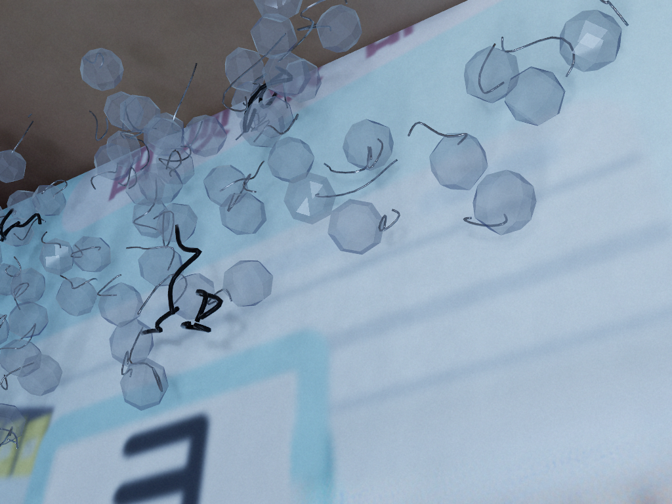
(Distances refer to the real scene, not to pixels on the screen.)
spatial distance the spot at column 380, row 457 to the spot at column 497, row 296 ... 3.8 cm.
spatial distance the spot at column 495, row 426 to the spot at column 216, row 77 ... 15.5 cm.
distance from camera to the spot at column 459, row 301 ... 14.0 cm.
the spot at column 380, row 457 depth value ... 13.2 cm.
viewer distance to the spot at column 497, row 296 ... 13.5 cm.
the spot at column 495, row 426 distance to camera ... 12.1 cm.
